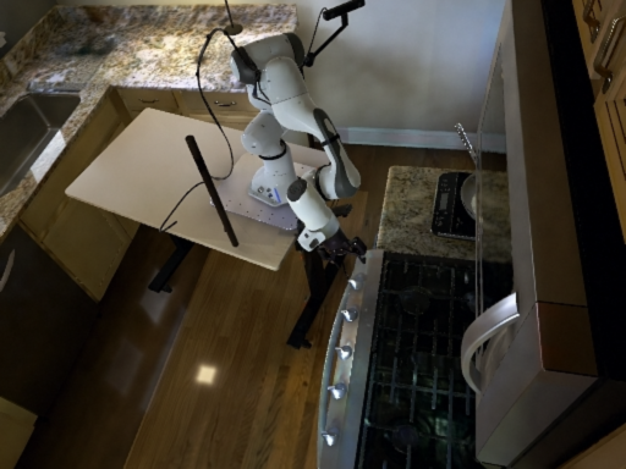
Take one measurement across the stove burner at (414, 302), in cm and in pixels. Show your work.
Real span ≈ 9.0 cm
Endpoints: (401, 302), (429, 302)
Span in the image = 429 − 401 = 28 px
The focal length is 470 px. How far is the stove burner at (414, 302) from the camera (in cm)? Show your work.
Depth = focal length × real span / span in the image = 470 × 9.0 / 28 = 151.1 cm
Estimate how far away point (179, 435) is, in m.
2.24
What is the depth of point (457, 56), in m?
2.67
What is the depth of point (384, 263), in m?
1.62
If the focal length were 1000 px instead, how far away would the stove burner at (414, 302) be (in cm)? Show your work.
Depth = focal length × real span / span in the image = 1000 × 9.0 / 28 = 321.4 cm
